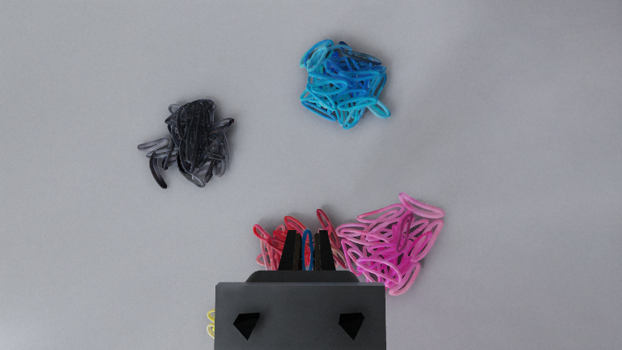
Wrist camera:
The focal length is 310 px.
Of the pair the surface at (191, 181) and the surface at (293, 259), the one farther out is the surface at (191, 181).
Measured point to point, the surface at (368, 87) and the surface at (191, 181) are 13.1 centimeters apart.
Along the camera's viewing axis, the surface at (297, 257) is 12.9 centimeters out.
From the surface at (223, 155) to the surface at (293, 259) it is 10.1 centimeters.
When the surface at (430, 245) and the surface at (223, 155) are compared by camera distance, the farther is the surface at (223, 155).
